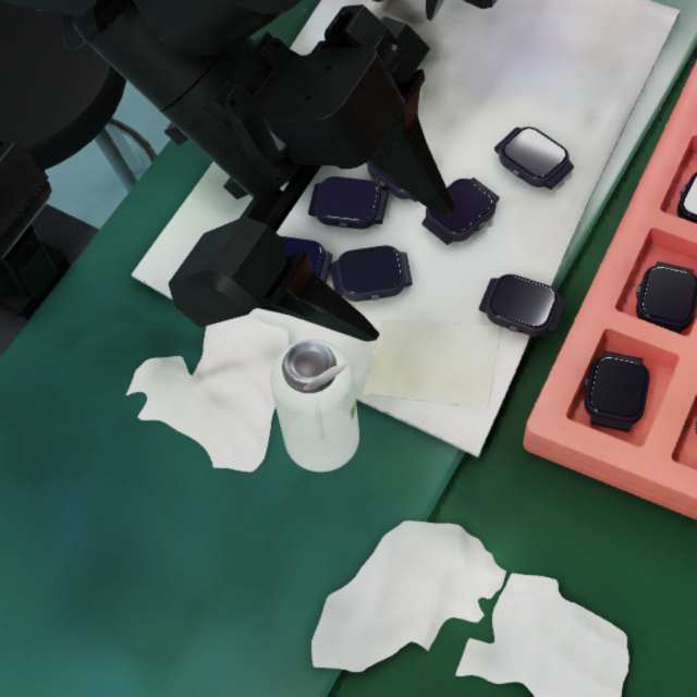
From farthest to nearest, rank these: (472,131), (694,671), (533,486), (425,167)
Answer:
(472,131) → (533,486) → (694,671) → (425,167)

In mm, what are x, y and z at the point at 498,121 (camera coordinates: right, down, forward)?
(127, -193, 1019)

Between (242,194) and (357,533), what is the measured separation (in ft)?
1.073

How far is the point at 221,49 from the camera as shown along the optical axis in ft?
1.741

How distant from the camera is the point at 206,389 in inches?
35.92

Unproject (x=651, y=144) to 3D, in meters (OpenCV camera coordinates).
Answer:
(0.258, -0.174, 1.020)

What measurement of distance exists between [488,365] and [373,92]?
402 millimetres

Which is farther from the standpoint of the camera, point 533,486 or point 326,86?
point 533,486

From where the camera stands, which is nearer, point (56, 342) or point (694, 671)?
point (694, 671)

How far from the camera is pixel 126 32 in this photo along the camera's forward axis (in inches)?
21.51

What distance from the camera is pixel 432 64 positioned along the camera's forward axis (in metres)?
1.052

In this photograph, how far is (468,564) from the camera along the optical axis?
847mm

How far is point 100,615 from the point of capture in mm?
837

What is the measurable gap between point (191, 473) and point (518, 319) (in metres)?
0.272

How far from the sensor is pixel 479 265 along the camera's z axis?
0.952 meters

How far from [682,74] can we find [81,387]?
1.908 feet

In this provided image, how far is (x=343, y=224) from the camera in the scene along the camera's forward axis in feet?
3.160
